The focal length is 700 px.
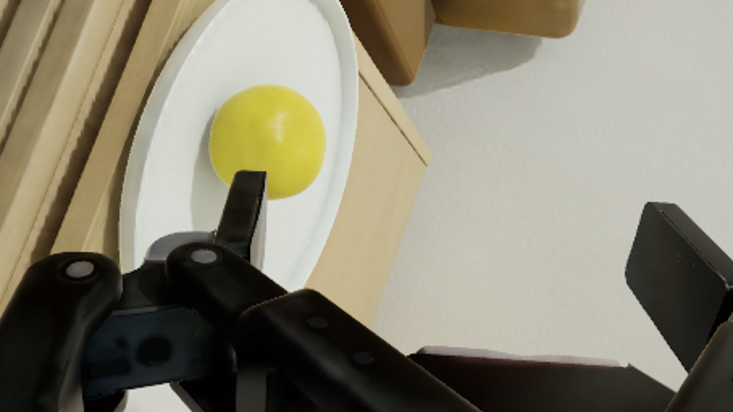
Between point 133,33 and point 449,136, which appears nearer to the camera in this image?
point 133,33

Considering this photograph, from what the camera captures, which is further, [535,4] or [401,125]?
[535,4]

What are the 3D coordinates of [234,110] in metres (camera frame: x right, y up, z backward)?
(-0.073, 0.052, -0.385)

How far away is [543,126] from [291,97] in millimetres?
568

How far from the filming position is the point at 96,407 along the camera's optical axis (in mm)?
112

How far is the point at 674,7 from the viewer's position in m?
0.88

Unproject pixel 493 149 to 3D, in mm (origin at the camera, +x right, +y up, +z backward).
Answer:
(161, 72, -905)

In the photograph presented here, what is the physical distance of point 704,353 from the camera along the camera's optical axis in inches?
3.84

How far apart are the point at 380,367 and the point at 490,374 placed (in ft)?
0.06

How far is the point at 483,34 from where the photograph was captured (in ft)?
3.09

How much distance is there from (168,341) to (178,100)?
0.28 m

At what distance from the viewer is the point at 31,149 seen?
34.2cm

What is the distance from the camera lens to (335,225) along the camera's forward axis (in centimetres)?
64.8

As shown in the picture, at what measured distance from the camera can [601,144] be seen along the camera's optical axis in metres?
0.87

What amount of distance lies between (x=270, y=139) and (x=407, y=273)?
1.789 ft

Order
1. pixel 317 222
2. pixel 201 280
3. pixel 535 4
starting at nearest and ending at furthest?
pixel 201 280 → pixel 317 222 → pixel 535 4

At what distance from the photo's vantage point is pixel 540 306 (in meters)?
0.85
